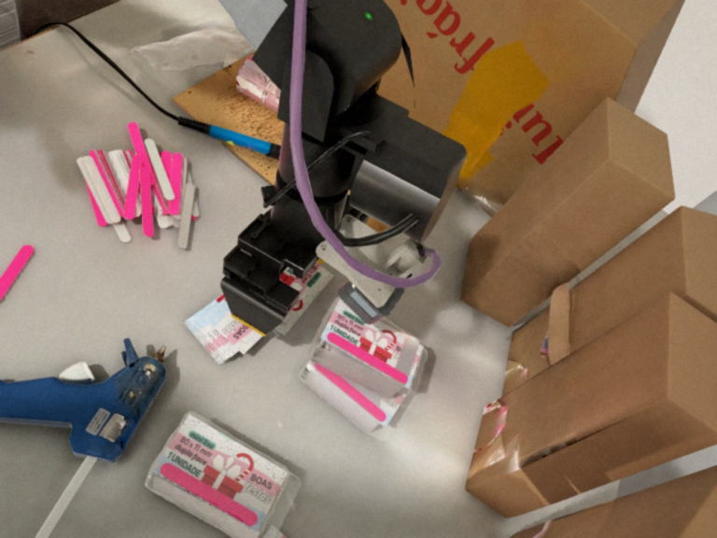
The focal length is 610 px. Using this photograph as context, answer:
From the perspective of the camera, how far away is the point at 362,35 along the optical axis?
0.364 metres

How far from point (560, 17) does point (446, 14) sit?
12.5cm

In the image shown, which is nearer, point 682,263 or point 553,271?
point 682,263

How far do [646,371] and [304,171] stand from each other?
0.274 metres

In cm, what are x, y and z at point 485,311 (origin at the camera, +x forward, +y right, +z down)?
(69.5, 14.4, 4.8)

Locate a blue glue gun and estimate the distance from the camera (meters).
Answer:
(93, 422), 0.453 meters

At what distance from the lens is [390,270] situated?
0.498 metres

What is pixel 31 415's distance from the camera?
0.443 metres

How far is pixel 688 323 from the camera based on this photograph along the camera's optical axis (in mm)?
434

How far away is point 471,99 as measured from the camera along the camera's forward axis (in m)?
0.696

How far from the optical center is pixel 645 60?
0.662 m

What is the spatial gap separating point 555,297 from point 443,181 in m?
0.274

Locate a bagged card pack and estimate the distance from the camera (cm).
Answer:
(233, 473), 46.0 cm

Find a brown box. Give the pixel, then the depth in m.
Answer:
(653, 381), 0.407 m

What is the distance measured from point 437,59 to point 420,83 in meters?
0.041

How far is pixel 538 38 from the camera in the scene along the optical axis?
1.995 ft

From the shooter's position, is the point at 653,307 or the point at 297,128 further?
the point at 653,307

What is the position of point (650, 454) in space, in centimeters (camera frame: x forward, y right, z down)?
(42.7, 20.4, 12.9)

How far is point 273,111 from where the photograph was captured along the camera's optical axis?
2.415ft

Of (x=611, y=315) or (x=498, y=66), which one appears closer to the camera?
(x=611, y=315)
